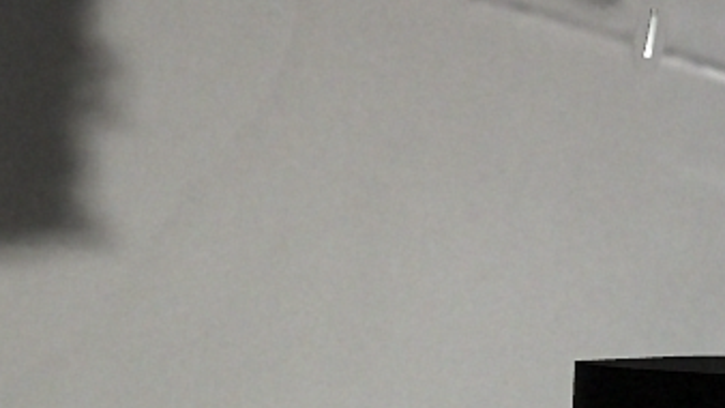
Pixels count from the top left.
Less than 50 cm between the lens and pixel (7, 344)? Yes or no? yes
Tell me the distance from the camera to pixel (74, 327). It's about 21.1 cm away.
What depth does the camera see pixel (376, 82) at? About 23.2 cm from the camera.
Could you estimate how far pixel (447, 361) is from the camera? About 23.8 cm from the camera.
Pixel (1, 136) or pixel (659, 202), which one's closer? Closer: pixel (1, 136)
What's the z-distance of pixel (610, 80) from the camera? Roughly 25.3 cm from the viewpoint.
Give an estimate of the distance between pixel (447, 361) and pixel (376, 82). Straight line: 5.5 cm.
Let me check the distance from pixel (1, 136) to pixel (610, 80). Approximately 11.7 cm.
